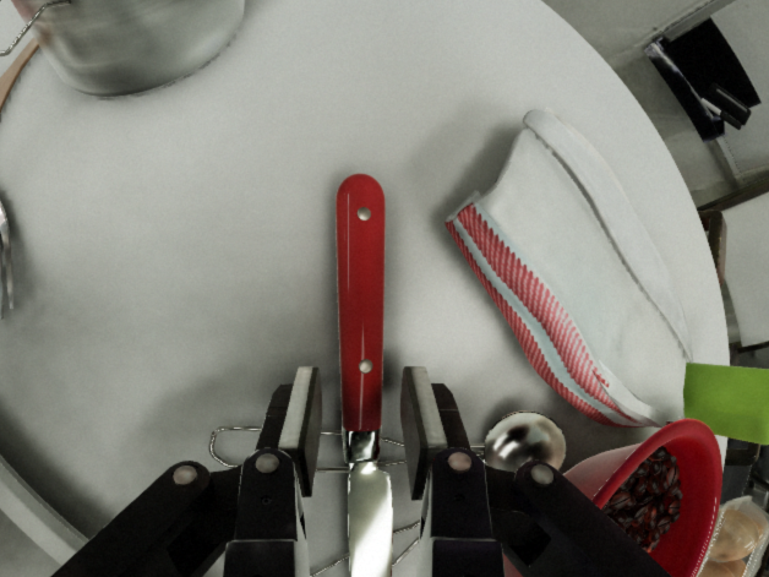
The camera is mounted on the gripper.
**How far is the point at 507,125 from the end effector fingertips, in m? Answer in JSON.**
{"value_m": 0.139}

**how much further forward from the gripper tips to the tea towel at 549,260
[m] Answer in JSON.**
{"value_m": 0.008}

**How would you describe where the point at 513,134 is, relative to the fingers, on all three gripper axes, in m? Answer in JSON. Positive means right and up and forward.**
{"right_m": 0.073, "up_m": 0.085, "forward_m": 0.079}

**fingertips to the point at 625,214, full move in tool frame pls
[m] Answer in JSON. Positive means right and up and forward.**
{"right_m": 0.122, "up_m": 0.056, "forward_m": 0.048}

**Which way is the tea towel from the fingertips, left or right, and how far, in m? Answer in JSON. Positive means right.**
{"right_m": 0.060}

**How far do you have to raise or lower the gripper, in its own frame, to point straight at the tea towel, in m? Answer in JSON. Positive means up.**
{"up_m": 0.043}

